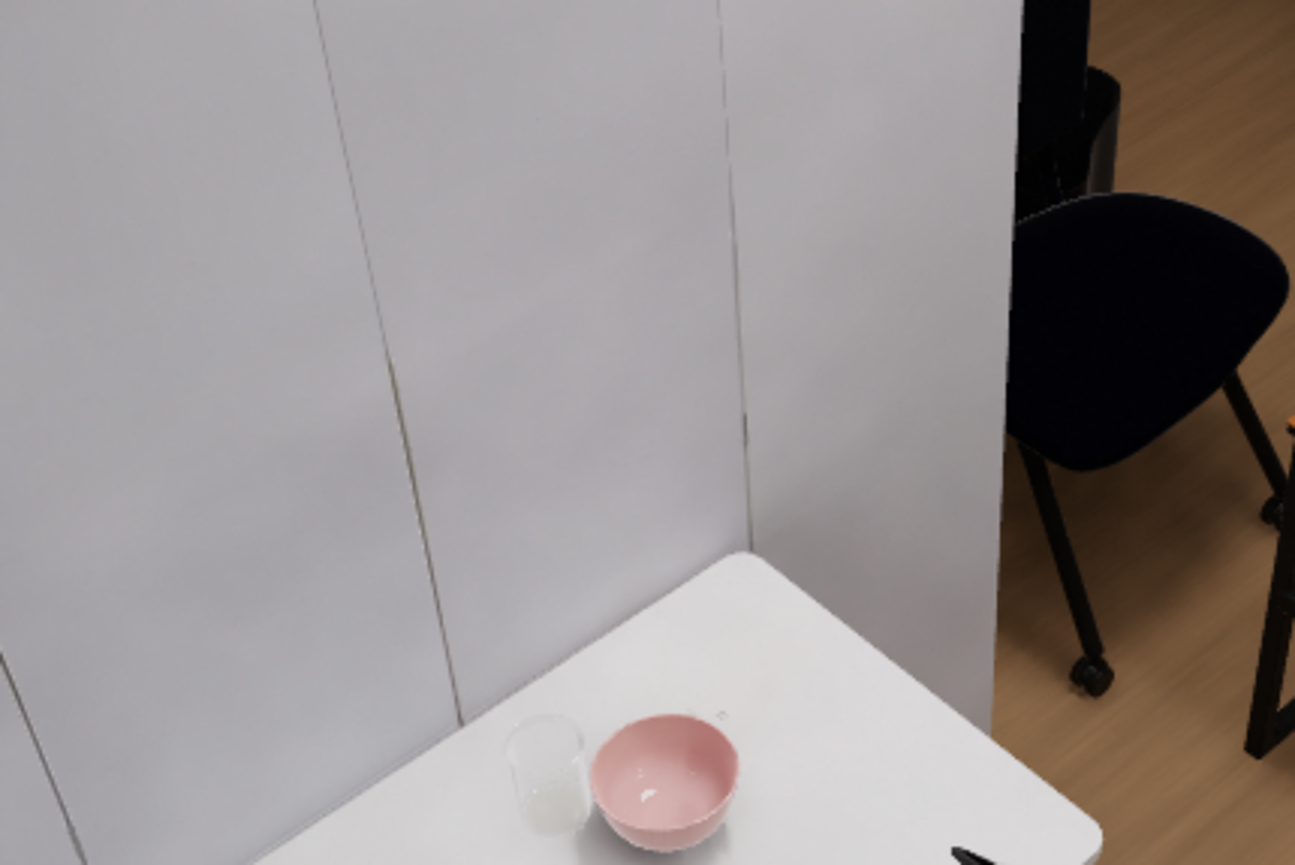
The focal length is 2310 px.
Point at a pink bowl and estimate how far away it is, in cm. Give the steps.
Pixel: (649, 785)
Edges: (590, 782), (737, 782)
Apparent size = 737 - 590 = 147 px
Physical size: about 14.7 cm
Distance = focal length * physical size / apparent size = 2310 * 14.7 / 147 = 231.0 cm
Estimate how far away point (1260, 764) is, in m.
3.327
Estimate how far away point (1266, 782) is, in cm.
330.4
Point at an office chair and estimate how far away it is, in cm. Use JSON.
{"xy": [1100, 387], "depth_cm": 317.7}
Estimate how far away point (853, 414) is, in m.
2.642
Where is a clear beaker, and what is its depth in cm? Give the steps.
Pixel: (552, 761)
Edges: (540, 714), (554, 837)
Apparent size = sqrt((554 - 540)^2 + (837 - 714)^2) = 124 px
Physical size: about 12.4 cm
Distance = focal length * physical size / apparent size = 2310 * 12.4 / 124 = 231.0 cm
